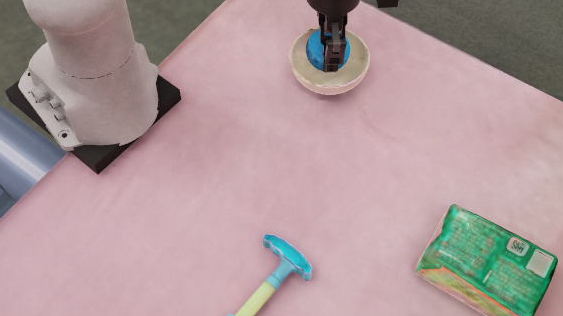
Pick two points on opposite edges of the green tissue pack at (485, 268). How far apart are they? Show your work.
Real size ≈ 10.4 cm
Edges: (467, 304), (507, 230)
Apparent size = sqrt((507 - 467)^2 + (304 - 230)^2) = 84 px
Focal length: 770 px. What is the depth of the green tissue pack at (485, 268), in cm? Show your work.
Distance = focal length * real size / apparent size = 770 * 10.4 / 84 = 95.3 cm
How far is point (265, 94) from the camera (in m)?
1.174
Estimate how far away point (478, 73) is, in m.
1.179
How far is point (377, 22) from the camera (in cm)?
125.5
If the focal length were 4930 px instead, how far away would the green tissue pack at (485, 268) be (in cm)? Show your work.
Distance = focal length * real size / apparent size = 4930 * 10.4 / 84 = 610.4 cm
